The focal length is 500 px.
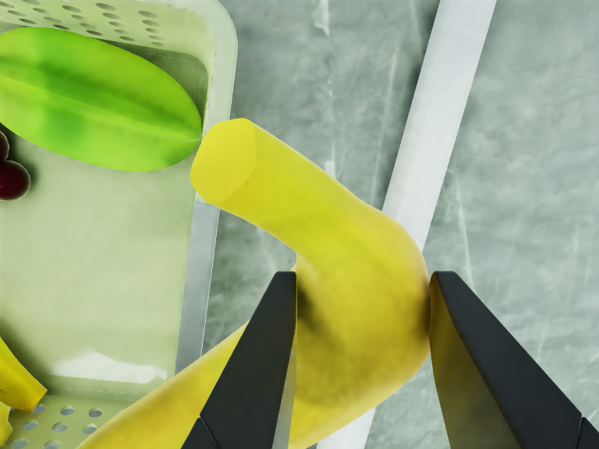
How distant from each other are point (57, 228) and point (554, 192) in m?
0.265

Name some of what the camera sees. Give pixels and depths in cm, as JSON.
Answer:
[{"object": "yellow banana", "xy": [370, 318], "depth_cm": 8.9}, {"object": "green fruit", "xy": [106, 121], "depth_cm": 20.6}]

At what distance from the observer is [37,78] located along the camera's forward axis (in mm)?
196

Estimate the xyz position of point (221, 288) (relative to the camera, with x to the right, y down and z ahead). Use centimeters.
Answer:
(-4.2, 3.5, 27.1)

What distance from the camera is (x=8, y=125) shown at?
21.1cm

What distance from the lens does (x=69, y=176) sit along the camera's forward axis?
0.247m

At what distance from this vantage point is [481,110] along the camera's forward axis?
0.266 m

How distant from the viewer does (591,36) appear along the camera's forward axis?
264 millimetres

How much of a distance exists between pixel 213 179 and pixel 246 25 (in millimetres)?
205

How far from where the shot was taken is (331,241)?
0.074 metres

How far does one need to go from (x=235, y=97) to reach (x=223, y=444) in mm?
208

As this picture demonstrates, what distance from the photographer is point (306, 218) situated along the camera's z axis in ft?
0.222

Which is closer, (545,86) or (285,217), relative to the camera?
(285,217)

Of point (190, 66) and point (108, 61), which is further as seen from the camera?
point (190, 66)

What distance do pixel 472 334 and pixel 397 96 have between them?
19.8cm

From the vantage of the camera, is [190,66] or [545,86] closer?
[190,66]

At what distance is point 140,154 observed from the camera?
8.59 inches

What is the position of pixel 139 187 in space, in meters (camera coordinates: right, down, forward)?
(-0.080, -0.019, 0.252)
